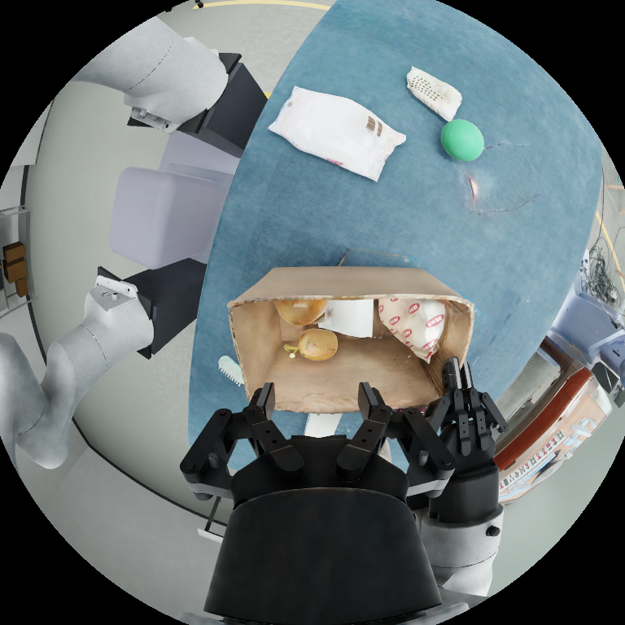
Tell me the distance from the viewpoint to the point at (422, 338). 23.9 cm.
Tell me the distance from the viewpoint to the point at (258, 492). 7.6 cm.
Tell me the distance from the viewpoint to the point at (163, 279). 50.4 cm.
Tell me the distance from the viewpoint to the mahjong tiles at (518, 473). 55.7 cm.
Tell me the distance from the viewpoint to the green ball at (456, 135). 19.7 cm.
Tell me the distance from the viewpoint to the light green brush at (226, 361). 42.8 cm.
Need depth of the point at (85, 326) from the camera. About 27.7 cm.
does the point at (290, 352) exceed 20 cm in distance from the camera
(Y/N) Y
